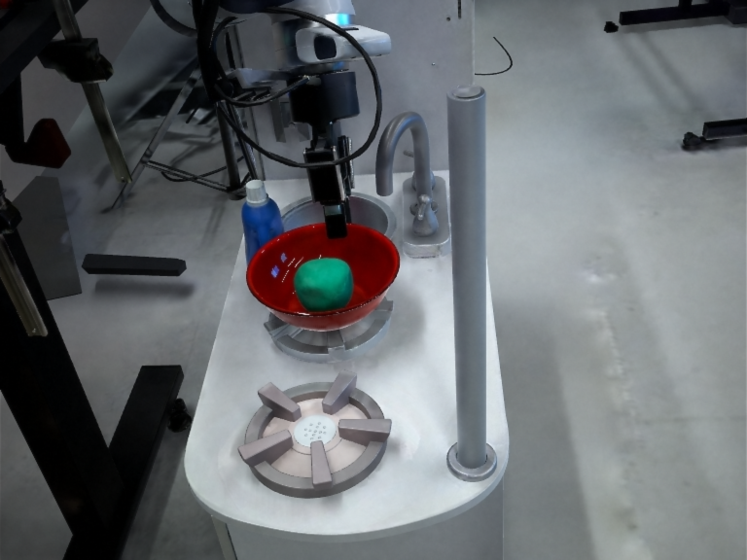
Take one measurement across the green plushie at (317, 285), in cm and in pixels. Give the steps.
Physical size ≈ 6.0 cm
Opposite edges: (294, 289), (353, 279)
Size in the image = √((353 − 294)² + (289 − 279)²) = 60 px
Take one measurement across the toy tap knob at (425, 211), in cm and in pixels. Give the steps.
Physical size ≈ 5.2 cm
Opposite edges: (425, 194), (425, 236)
Size in the image = 236 − 194 = 42 px
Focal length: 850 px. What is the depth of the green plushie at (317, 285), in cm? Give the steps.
Depth = focal length × physical size ÷ size in the image = 850 × 6.0 ÷ 60 = 85.0 cm
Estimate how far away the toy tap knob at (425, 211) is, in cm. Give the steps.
Depth = focal length × physical size ÷ size in the image = 850 × 5.2 ÷ 42 = 105.2 cm
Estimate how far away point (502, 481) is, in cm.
80.8
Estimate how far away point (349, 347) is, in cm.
87.2
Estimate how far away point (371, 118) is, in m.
1.11
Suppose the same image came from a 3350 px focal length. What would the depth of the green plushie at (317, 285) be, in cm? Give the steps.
Depth = focal length × physical size ÷ size in the image = 3350 × 6.0 ÷ 60 = 335.0 cm
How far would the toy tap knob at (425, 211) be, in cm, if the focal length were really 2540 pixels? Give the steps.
Depth = focal length × physical size ÷ size in the image = 2540 × 5.2 ÷ 42 = 314.5 cm
